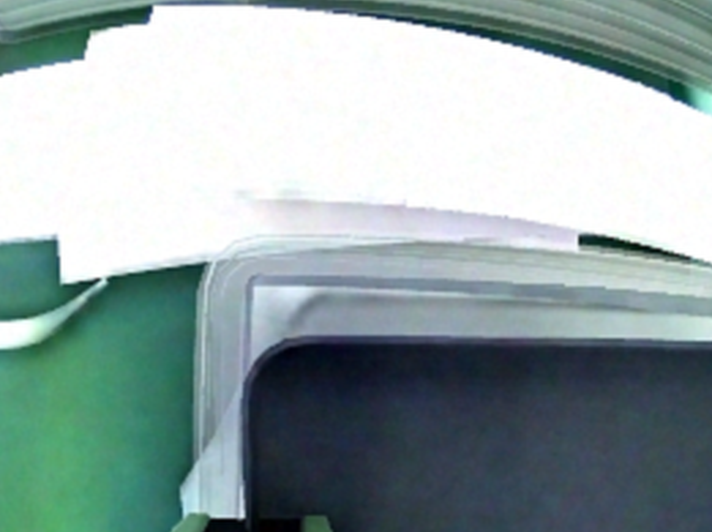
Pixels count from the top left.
distance camera to the white paper sheets at (495, 137) (millimetres) = 190
the point at (255, 77) distance from lens (millimetres) = 179
the point at (53, 195) vs the point at (470, 388) farther = point at (53, 195)
straight-line distance the point at (255, 77) to the white paper sheets at (495, 137) (millimetres) = 95
the point at (230, 173) or the point at (290, 391) in front = point at (290, 391)
depth at the point at (9, 121) (millimetres) = 171
camera depth of the point at (265, 416) (millimetres) = 83
